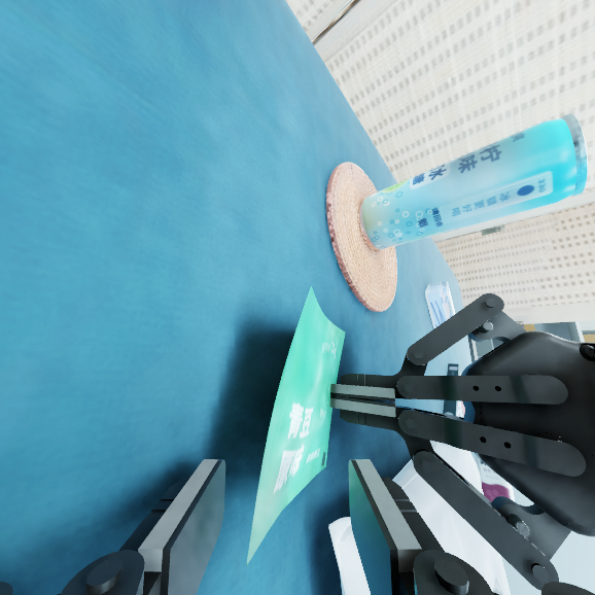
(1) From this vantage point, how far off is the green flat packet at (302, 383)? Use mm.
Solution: 106
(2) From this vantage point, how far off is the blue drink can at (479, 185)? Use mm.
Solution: 178
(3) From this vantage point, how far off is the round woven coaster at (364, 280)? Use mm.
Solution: 229
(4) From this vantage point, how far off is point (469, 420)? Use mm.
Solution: 130
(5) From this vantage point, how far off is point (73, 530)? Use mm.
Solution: 70
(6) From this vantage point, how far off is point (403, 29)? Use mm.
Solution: 376
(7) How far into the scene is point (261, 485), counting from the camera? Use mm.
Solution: 80
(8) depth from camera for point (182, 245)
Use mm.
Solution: 105
